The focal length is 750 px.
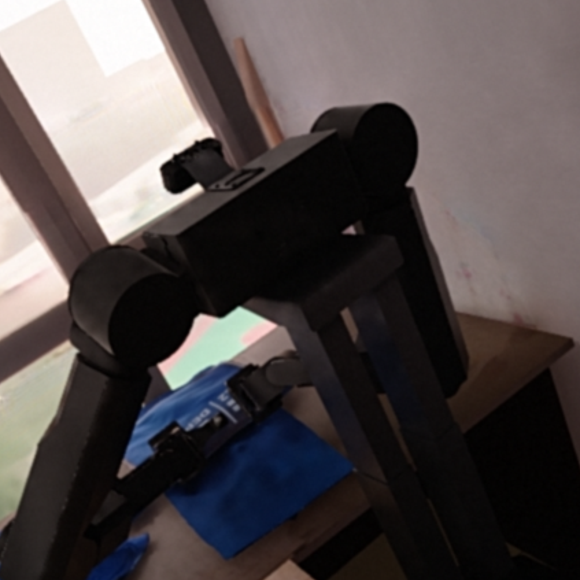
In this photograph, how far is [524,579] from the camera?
151.8 centimetres

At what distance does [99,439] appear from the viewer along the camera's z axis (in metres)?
0.883

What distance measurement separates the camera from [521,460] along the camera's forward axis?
65.03 inches

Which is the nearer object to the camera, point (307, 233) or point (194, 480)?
point (307, 233)

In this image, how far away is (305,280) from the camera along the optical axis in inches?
35.47

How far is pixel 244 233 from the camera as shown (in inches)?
35.88

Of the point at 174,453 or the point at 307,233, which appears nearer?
the point at 307,233

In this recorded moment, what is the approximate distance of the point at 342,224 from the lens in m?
0.990

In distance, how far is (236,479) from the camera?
1.355m

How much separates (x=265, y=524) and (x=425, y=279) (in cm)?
47.4

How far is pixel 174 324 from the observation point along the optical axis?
0.897 meters

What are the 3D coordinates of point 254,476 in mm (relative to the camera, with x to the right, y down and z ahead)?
(-65, 339, 1334)

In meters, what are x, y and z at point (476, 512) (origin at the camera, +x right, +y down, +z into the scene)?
(0.270, 0.320, 1.059)

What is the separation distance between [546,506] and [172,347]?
3.739 ft

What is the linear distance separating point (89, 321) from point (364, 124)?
0.438 metres

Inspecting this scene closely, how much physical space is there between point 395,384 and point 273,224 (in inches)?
10.69

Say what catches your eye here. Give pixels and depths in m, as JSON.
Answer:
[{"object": "blue shirt", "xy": [257, 480], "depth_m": 1.319}]

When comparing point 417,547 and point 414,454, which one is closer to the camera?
point 417,547
